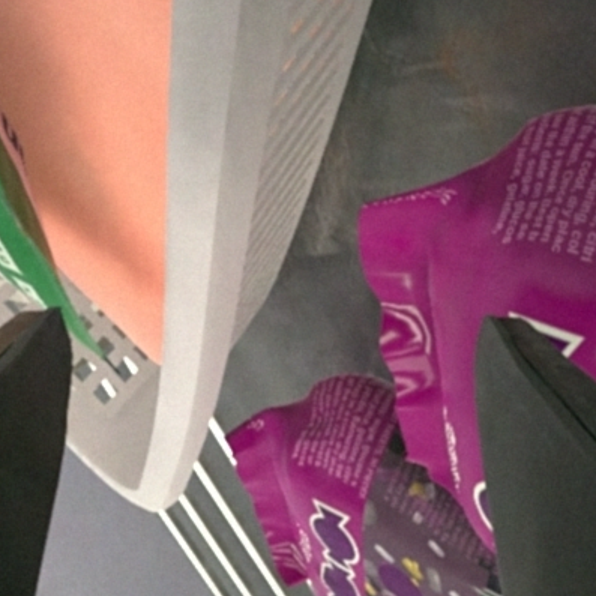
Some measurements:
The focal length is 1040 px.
- Between point (356, 461) and the white plastic basket @ (227, 111), which is nearer the lens?
- the white plastic basket @ (227, 111)
- Estimate depth: point (240, 553).
- 28.0 in
- Where along the depth axis is point (511, 15), counting from the camera?
- 9.6 in
- How far back from the lens is point (434, 269)?
- 8.2 in
- What depth does the camera see point (548, 236) at?
- 7.0 in
- i need the depth for point (515, 419)
- 5.1 in
- Tell me if point (428, 51) is nearer to the camera than 15 in.
- yes
- What's the length of the vector from the white plastic basket @ (227, 111) to point (428, 51)?
- 5.2 in
